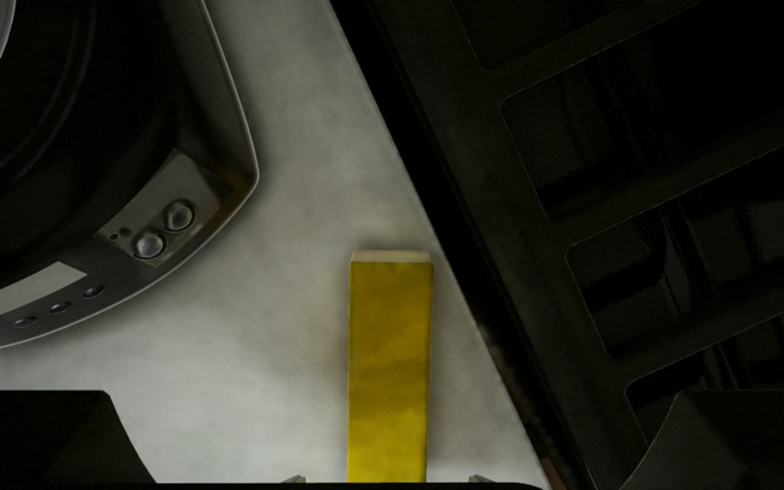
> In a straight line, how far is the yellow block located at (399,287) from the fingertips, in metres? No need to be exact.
0.06 m
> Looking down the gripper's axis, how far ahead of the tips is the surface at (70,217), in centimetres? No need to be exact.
4 cm
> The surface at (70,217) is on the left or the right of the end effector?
left
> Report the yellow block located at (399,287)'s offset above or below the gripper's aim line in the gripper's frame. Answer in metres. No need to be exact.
up by 0.04 m
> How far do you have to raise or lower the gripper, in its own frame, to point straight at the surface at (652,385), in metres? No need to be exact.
down by 0.02 m
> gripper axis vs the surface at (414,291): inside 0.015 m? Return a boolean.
false
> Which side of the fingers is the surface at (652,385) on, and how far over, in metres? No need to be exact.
right by 0.11 m
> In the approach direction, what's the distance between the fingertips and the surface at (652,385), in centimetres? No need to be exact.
6 cm
